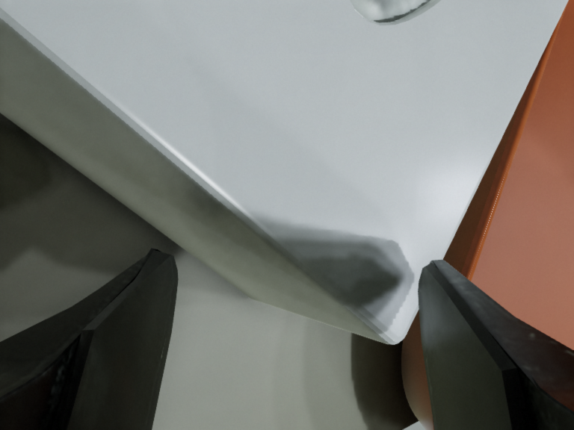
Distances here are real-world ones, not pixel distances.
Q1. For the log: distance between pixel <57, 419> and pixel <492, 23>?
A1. Approximately 142 millimeters.

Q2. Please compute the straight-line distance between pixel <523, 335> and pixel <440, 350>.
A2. Approximately 30 millimeters.

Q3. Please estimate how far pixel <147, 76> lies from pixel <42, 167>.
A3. Approximately 64 millimeters.

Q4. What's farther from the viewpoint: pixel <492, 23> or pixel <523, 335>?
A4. Pixel <492, 23>.

